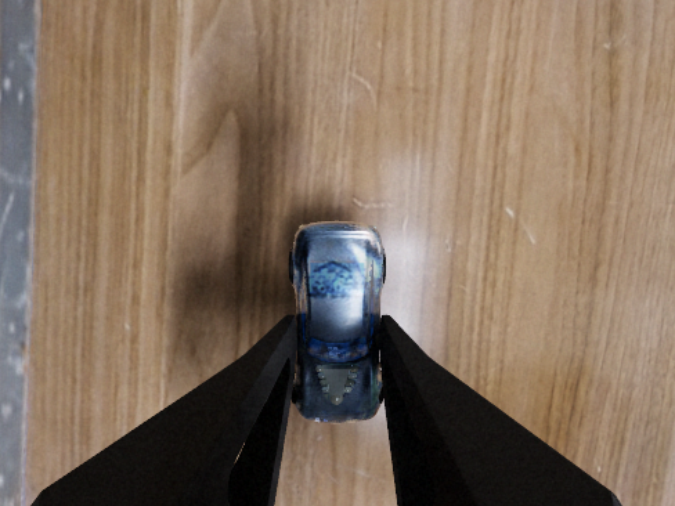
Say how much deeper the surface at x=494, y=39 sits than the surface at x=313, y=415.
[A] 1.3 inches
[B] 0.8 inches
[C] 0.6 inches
[A] 1.3 inches

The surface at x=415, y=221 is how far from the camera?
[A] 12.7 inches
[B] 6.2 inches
[B] 6.2 inches

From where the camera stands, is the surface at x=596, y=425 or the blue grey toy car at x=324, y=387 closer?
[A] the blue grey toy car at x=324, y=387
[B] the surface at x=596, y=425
[A] the blue grey toy car at x=324, y=387

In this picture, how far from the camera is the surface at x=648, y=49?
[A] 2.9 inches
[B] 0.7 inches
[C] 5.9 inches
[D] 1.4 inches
[C] 5.9 inches

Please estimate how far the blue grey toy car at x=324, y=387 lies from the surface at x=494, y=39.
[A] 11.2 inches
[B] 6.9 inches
[B] 6.9 inches

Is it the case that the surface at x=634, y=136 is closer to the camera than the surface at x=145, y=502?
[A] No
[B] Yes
[A] No

